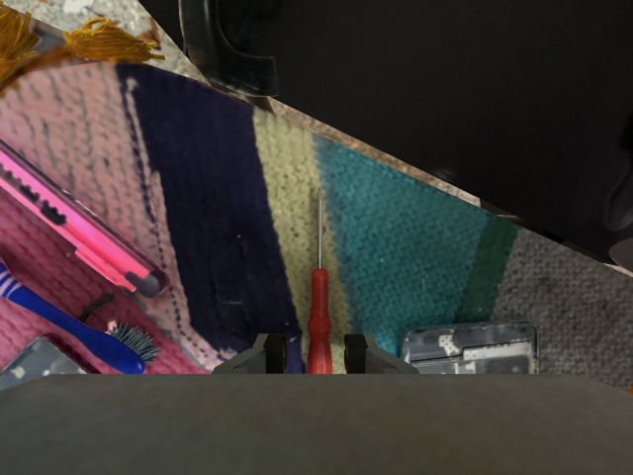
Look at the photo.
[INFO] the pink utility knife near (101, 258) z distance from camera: 136 mm.
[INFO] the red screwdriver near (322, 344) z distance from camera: 140 mm.
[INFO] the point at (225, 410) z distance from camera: 76 mm.
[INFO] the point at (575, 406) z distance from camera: 78 mm.
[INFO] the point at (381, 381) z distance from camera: 88 mm.
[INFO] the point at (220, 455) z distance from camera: 63 mm.
